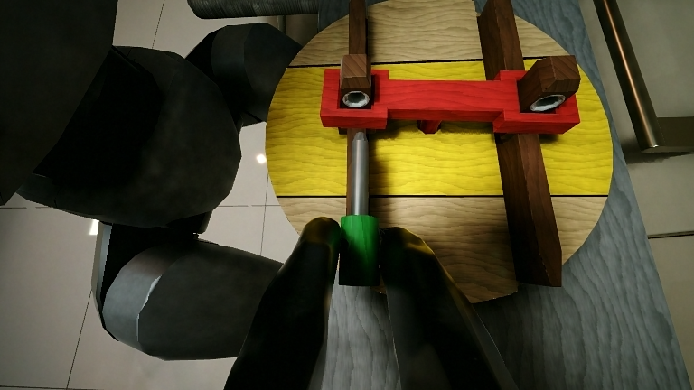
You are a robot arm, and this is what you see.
Is the gripper pointing at the red wooden bar at (428, 109) tightly enough, meaning within 2.5 centimetres? (Y/N)

N

Is the batten at (535, 226) left or right of the robot hand? Reply in plain English.

In the photo, the batten at (535, 226) is found to the right of the gripper.

In the approach direction, what's the distance between the fingertips and the batten at (535, 226)? Reply in plain English.

The gripper's remaining advance to be level with the batten at (535, 226) is 1.1 centimetres.

How far must I push the gripper forward so the fingertips line up with the red wooden bar at (428, 109)? Reply in plain English.

The red wooden bar at (428, 109) lies ahead of the gripper tips, along the gripper axis, by 4.2 centimetres.

